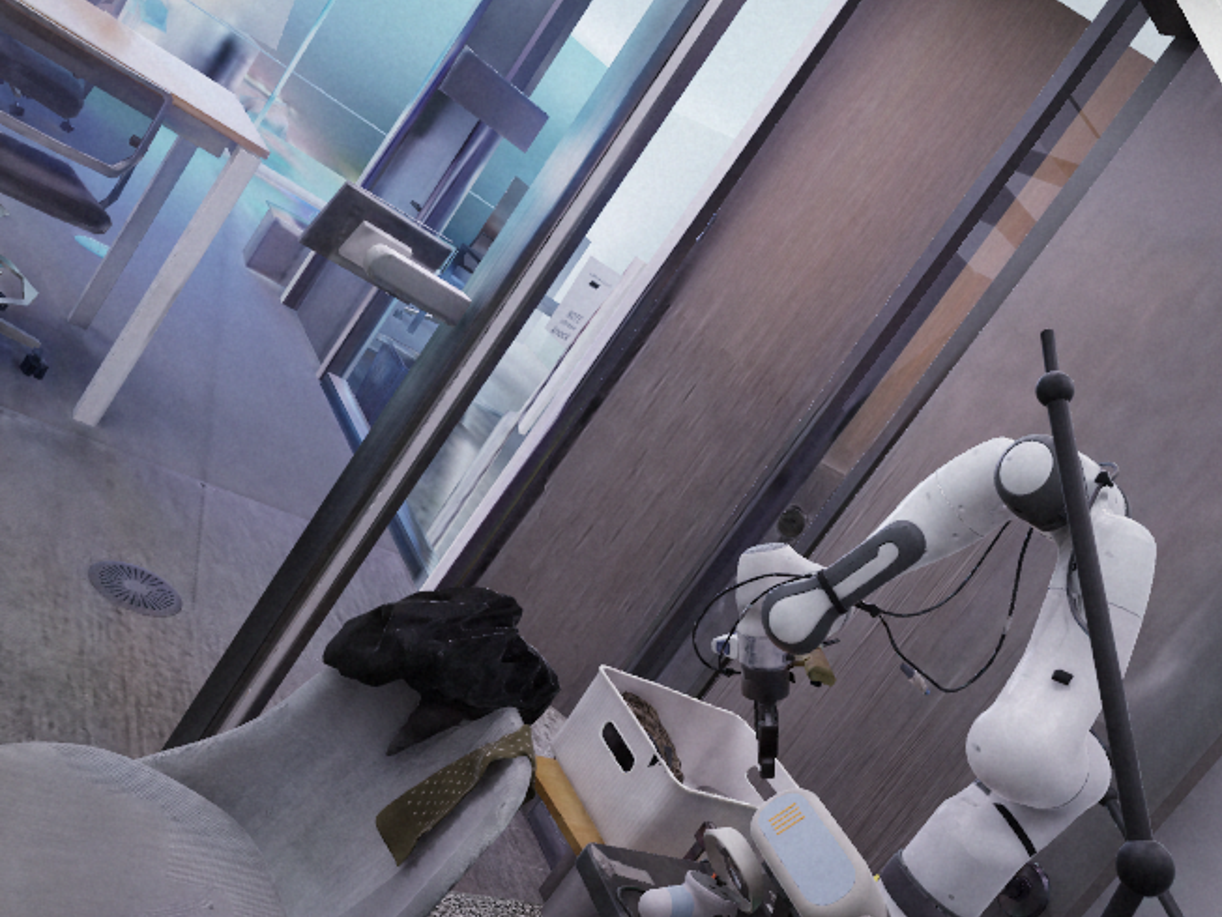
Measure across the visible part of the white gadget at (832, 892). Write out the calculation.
True span ≈ 8.0 cm
Opposite edges: (799, 914), (869, 870)
Apparent span = √((869 - 799)² + (914 - 870)²) = 83 px
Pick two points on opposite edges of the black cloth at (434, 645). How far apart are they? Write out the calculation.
True span ≈ 18.7 cm
Opposite edges: (423, 591), (452, 725)
Apparent span = √((452 - 423)² + (725 - 591)²) = 137 px
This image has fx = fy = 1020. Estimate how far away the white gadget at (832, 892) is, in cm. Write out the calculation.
Distance from the camera = focal length × true span / apparent span = 1020 × 8.0 / 83 = 98.3 cm
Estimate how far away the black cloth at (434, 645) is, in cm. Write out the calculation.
Distance from the camera = focal length × true span / apparent span = 1020 × 18.7 / 137 = 139.2 cm
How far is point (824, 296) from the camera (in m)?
3.216
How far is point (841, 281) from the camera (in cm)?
320.4
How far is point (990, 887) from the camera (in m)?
1.160
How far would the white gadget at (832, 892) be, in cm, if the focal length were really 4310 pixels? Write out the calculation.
Distance from the camera = focal length × true span / apparent span = 4310 × 8.0 / 83 = 415.4 cm
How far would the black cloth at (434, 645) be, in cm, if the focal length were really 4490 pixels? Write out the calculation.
Distance from the camera = focal length × true span / apparent span = 4490 × 18.7 / 137 = 612.9 cm
